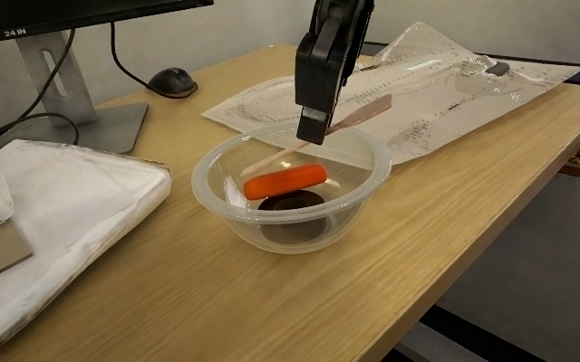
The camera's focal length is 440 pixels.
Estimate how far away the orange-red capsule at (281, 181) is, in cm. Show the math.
Physical size ≈ 8.6 cm
Edge pixels: (242, 191), (326, 170)
Apparent size = sqrt((326 - 242)^2 + (191 - 170)^2) = 87 px
Depth = focal length * physical size / apparent size = 440 * 8.6 / 87 = 43.5 cm
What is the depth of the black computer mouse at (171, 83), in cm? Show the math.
Physical size ≈ 4.9 cm
Edge pixels: (171, 68), (171, 93)
Apparent size = 93 - 68 = 25 px
Depth = focal length * physical size / apparent size = 440 * 4.9 / 25 = 86.2 cm
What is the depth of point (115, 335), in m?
0.347
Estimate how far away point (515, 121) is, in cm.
58.0
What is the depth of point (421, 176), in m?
0.492
